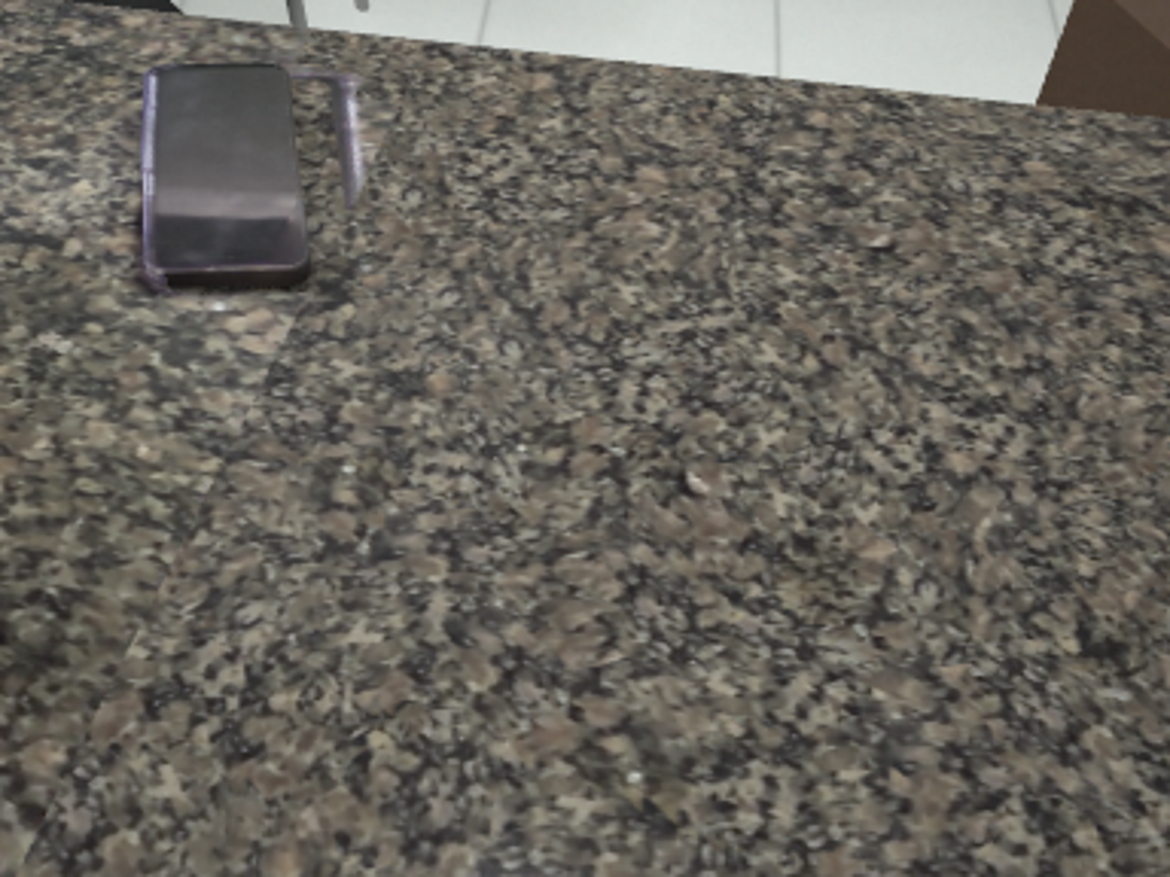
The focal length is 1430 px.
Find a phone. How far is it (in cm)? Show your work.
Position in the image: (236, 147)
Edges: (143, 177), (298, 172)
Size in pixels = √((298 − 143)² + (177 − 172)²) = 155 px
Physical size ≈ 7.6 cm
Depth = focal length × physical size ÷ size in pixels = 1430 × 7.6 ÷ 155 = 70.1 cm
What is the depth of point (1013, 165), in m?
0.798
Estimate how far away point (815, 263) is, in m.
0.732
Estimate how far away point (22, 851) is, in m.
0.500
